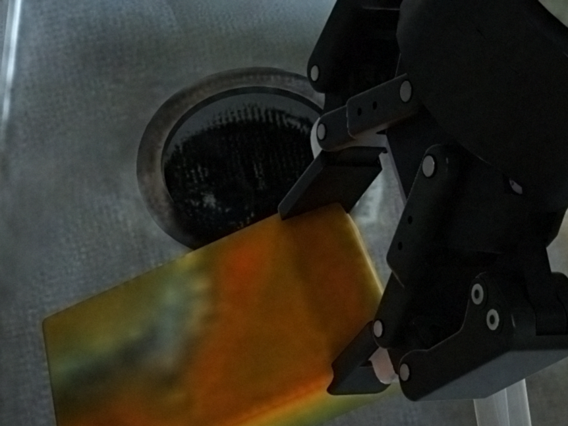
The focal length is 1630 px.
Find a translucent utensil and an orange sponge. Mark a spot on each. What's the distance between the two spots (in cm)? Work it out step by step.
Translucent utensil: pixel (511, 423), depth ≈ 61.6 cm
Orange sponge: pixel (256, 370), depth ≈ 51.6 cm
Difference across the image ≈ 9.5 cm
Depth difference = 61.6 − 51.6 = 10.0 cm
Distance = √(difference across the image² + depth difference²) = √(9.5² + 10.0²) = 13.8 cm
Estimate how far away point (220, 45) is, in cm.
75.1
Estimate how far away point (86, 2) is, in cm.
76.3
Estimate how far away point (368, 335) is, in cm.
48.8
